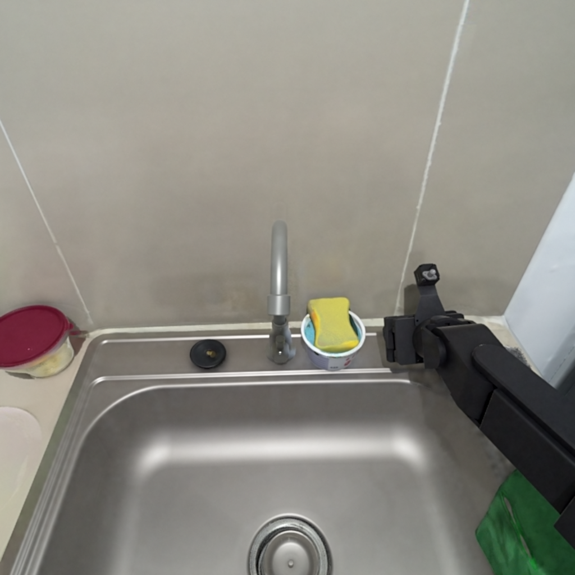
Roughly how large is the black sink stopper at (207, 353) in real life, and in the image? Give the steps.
True size ≈ 5.8 cm
Edge pixels: (189, 353), (226, 353)
Apparent size = 226 − 189 = 37 px
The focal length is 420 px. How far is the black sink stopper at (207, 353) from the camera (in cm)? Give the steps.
Depth = focal length × true size / apparent size = 420 × 5.8 / 37 = 65.8 cm
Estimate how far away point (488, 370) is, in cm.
42.5
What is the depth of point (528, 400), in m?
0.39
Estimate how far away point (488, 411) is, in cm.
42.7
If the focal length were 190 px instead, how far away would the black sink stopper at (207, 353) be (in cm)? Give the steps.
Depth = focal length × true size / apparent size = 190 × 5.8 / 37 = 29.8 cm
